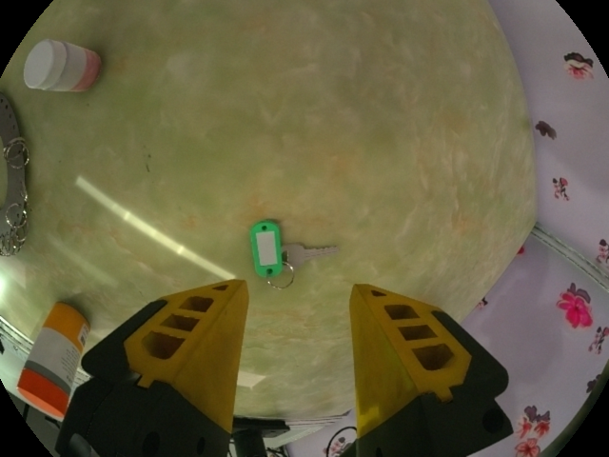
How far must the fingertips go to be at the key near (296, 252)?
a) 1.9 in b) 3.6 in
b) 3.6 in
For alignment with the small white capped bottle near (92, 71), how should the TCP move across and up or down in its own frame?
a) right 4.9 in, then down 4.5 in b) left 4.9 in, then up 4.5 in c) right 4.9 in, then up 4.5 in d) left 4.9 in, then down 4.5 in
b) left 4.9 in, then up 4.5 in
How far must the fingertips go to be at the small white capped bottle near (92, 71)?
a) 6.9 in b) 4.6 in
a) 6.9 in
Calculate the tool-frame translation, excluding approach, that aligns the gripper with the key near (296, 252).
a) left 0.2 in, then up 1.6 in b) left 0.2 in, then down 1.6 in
b) left 0.2 in, then down 1.6 in
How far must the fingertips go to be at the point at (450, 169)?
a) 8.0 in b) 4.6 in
a) 8.0 in
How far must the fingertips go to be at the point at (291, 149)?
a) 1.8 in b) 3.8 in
b) 3.8 in
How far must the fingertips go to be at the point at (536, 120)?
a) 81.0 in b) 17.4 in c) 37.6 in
b) 17.4 in
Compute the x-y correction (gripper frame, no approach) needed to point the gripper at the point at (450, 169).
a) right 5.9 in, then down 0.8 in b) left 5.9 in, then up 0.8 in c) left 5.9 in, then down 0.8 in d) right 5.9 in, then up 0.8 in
d) right 5.9 in, then up 0.8 in
